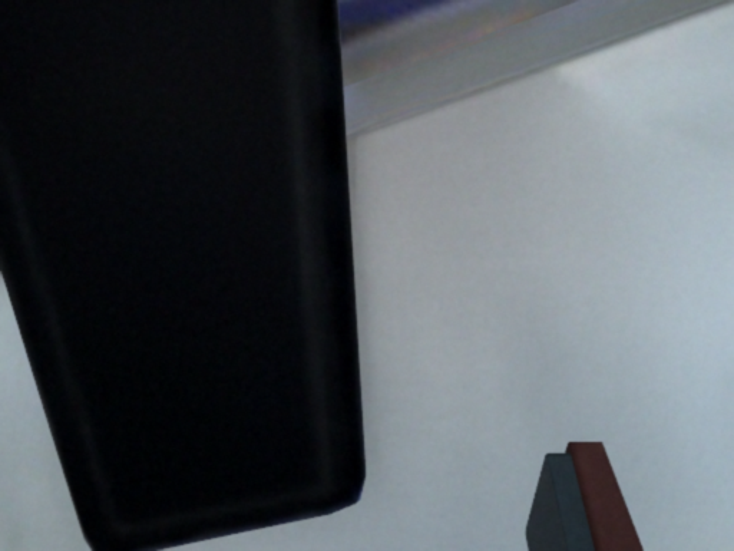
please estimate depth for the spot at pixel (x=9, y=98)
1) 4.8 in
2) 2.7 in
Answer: 1)
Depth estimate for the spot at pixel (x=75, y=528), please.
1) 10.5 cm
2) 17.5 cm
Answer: 2)
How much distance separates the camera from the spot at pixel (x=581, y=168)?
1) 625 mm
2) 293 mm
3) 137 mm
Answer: 3)
